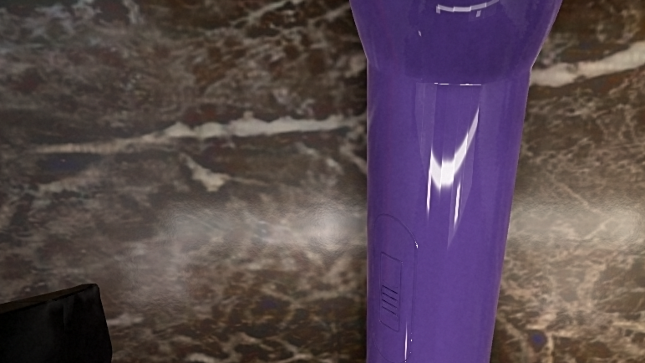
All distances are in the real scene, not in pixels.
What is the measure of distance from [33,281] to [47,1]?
0.08 metres

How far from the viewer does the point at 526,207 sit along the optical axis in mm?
172

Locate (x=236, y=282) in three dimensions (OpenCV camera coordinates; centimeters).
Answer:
(-2.5, 3.0, 18.8)

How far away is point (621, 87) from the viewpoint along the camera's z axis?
15.8 cm

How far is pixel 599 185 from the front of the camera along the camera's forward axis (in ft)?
0.55

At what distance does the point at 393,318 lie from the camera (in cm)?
14.9

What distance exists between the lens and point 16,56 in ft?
0.55

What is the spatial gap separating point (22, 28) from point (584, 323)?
17.7 cm

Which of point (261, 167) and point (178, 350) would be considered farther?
point (178, 350)

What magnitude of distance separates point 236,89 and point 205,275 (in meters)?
0.06

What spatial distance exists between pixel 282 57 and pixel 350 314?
7.9 centimetres

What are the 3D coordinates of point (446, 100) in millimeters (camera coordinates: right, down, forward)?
(24, -16, 121)

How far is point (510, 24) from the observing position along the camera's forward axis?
11.2 centimetres

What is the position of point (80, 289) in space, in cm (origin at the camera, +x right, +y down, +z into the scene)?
(-3.6, 1.6, 9.7)

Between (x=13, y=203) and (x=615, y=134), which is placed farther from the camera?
(x=13, y=203)

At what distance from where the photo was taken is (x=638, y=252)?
6.89 inches

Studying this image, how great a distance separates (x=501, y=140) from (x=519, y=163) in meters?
0.04

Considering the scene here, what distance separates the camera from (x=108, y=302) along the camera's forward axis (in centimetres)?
19.4

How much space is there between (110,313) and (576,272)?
14.0cm

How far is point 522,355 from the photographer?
19.1cm

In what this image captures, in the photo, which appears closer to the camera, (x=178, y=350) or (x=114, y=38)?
(x=114, y=38)
